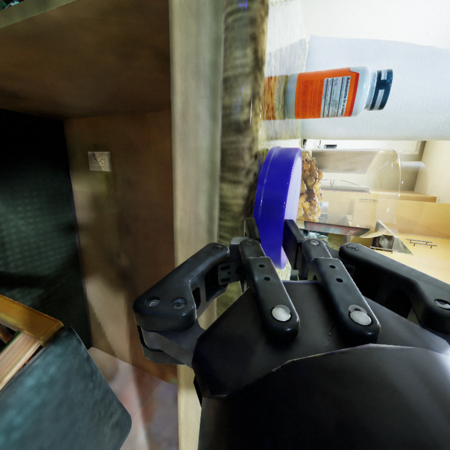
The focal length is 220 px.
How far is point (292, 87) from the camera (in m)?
0.257
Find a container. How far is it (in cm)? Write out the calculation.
Location: (340, 190)
Edge pixels: (361, 237), (362, 148)
Size in pixels = sqrt((362 - 361)^2 + (237 - 148)^2) = 89 px
True size ≈ 12.6 cm
Depth = focal length * true size / size in pixels = 220 * 12.6 / 89 = 31.1 cm
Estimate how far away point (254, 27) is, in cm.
16.5
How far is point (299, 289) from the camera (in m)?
0.095
